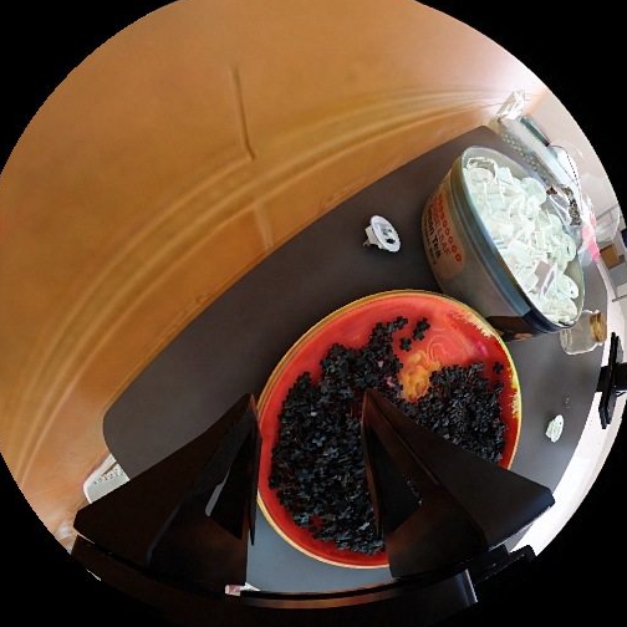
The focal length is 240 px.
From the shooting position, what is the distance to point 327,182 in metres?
0.166

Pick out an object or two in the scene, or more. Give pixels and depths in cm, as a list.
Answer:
- round tin (467, 258): 14.2 cm
- round red dish (464, 326): 16.5 cm

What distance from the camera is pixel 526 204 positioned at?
137mm

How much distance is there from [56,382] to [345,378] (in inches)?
7.63

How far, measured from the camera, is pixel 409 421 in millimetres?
64

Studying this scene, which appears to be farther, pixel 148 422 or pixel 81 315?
pixel 148 422

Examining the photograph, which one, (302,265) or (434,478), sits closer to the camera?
(434,478)

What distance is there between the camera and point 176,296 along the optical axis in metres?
0.138

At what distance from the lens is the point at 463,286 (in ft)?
0.517

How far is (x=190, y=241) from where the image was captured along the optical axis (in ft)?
0.359

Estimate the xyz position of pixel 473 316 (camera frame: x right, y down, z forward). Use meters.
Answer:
(0.125, 0.002, 0.155)

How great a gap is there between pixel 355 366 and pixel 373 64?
0.642ft

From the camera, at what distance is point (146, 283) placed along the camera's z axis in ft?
0.338

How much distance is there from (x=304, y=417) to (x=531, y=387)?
0.819 ft

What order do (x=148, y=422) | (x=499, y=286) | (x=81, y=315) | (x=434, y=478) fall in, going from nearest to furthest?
(x=434, y=478), (x=81, y=315), (x=499, y=286), (x=148, y=422)

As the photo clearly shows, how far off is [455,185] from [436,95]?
109 mm

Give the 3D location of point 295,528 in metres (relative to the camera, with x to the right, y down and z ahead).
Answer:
(-0.013, 0.153, 0.118)

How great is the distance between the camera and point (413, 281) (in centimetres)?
18.6
